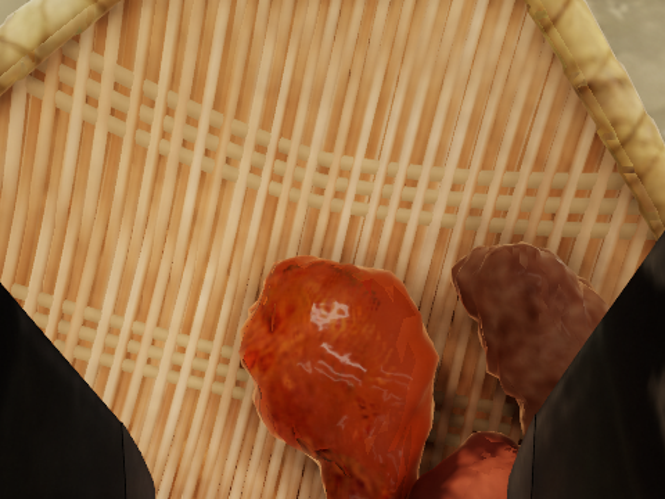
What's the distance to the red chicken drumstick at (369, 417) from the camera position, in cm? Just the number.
13
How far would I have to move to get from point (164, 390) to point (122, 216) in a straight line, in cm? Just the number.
3
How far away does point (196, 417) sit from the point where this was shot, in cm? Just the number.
15
